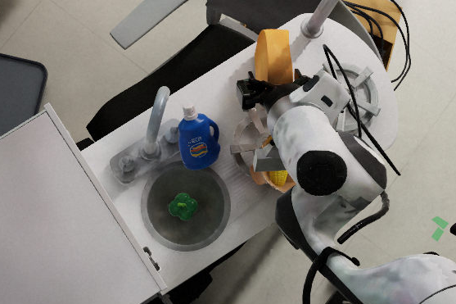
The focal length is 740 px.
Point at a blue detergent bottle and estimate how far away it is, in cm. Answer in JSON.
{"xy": [199, 154], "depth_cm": 129.9}
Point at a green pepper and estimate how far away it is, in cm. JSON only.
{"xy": [183, 204], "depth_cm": 133.1}
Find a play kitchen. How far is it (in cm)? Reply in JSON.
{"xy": [35, 196], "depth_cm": 95.6}
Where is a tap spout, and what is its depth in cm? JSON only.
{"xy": [161, 98], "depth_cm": 120.5}
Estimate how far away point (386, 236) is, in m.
2.260
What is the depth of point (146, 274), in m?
0.950
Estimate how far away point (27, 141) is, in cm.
96.5
